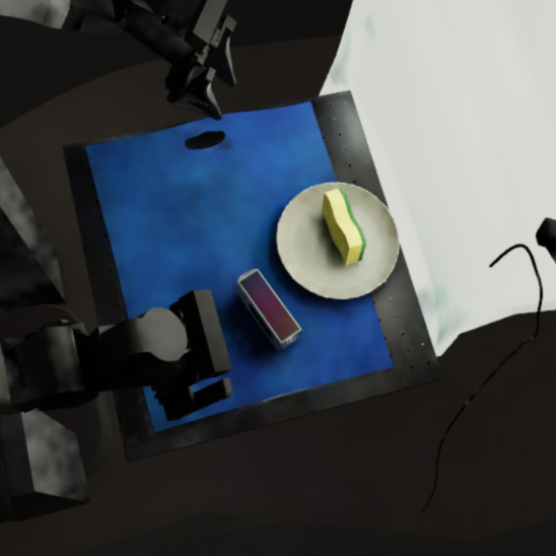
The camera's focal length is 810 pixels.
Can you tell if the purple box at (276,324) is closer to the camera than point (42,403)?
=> no
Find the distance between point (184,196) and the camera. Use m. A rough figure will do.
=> roughly 1.3 m
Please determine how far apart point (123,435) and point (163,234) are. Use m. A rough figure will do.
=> roughly 0.3 m
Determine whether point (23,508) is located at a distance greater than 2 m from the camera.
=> no
